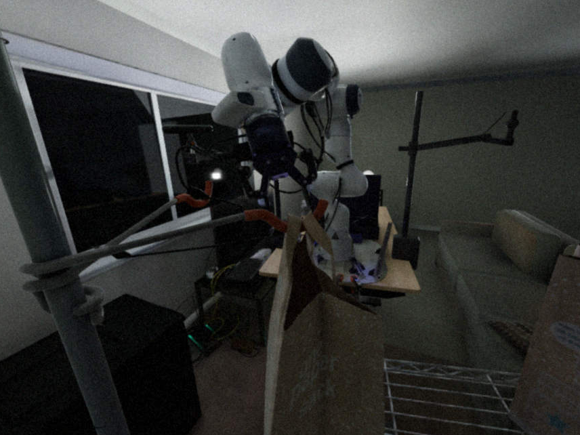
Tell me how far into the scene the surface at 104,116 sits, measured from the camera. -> Approximately 1.49 metres.
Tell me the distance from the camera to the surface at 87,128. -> Approximately 1.43 metres.
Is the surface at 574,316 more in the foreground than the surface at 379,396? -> Nope.
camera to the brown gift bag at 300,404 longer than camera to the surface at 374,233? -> Nope.
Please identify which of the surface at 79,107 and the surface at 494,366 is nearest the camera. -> The surface at 494,366.
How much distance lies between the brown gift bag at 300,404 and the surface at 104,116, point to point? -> Approximately 1.87 metres.
